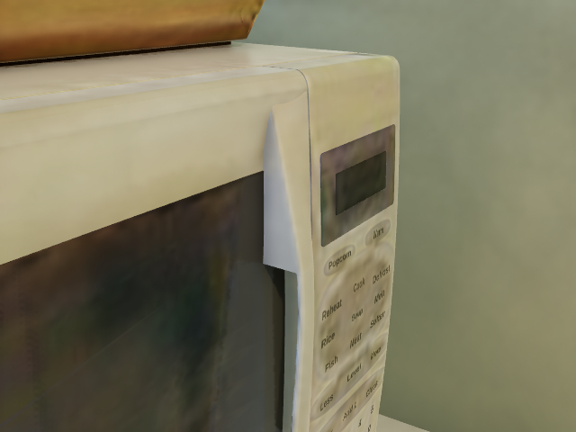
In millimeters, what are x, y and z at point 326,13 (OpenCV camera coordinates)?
(28, -146, 469)

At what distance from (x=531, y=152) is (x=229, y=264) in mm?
268

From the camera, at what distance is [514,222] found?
444mm

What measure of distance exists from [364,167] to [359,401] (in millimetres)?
134

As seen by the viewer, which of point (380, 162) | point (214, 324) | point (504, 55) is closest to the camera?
point (214, 324)

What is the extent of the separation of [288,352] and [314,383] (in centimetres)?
2.9

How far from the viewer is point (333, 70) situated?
0.895 ft

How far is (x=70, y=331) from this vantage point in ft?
0.576

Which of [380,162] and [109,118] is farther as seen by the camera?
[380,162]

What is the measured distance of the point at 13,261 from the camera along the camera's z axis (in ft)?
0.516

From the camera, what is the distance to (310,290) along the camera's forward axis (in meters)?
0.252

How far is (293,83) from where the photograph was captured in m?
0.248

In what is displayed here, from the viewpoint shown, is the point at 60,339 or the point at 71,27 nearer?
the point at 60,339

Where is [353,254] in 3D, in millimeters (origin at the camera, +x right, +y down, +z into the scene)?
(31, 18, 309)

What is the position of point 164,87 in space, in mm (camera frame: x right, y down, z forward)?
(-38, -39, 199)

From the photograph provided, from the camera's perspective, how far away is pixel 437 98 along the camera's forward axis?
1.464 feet

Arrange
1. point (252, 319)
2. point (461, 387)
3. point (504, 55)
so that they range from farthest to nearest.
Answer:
1. point (461, 387)
2. point (504, 55)
3. point (252, 319)

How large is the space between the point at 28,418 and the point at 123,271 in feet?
0.152

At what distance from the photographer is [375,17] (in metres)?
0.452

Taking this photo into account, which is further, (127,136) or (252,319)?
(252,319)

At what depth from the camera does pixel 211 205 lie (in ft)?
0.727

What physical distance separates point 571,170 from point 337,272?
0.674 ft

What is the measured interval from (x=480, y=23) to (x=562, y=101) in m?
0.072
